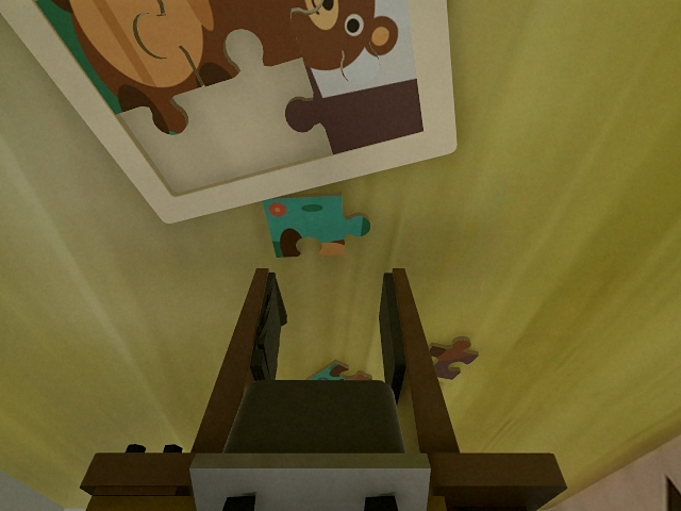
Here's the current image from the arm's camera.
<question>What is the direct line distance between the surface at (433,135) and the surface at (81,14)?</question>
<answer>approx 9.9 cm</answer>
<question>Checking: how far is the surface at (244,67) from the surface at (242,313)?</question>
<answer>Approximately 7.1 cm.</answer>
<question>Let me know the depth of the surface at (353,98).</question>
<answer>About 10.4 cm from the camera.</answer>
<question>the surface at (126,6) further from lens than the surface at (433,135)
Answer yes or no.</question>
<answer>No.</answer>
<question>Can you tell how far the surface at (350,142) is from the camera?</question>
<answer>Looks like 11.4 cm.</answer>
